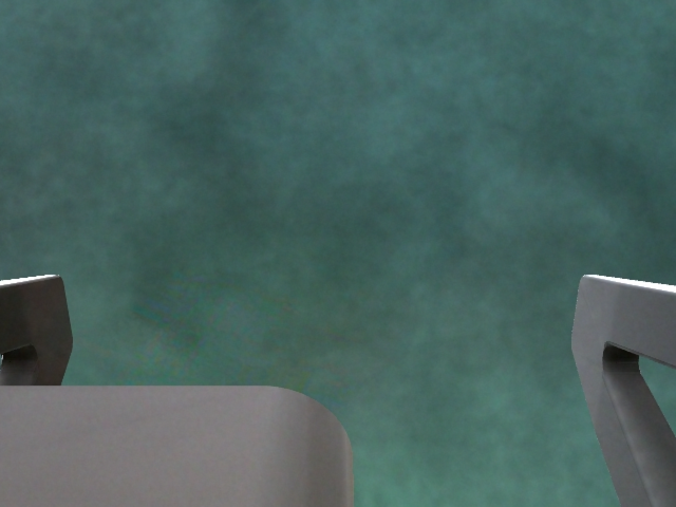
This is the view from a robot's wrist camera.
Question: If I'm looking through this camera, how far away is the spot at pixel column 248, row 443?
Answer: 1.7 inches

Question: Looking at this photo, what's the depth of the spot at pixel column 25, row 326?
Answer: 4.4 inches

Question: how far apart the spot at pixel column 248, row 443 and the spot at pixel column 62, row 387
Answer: 0.5 inches

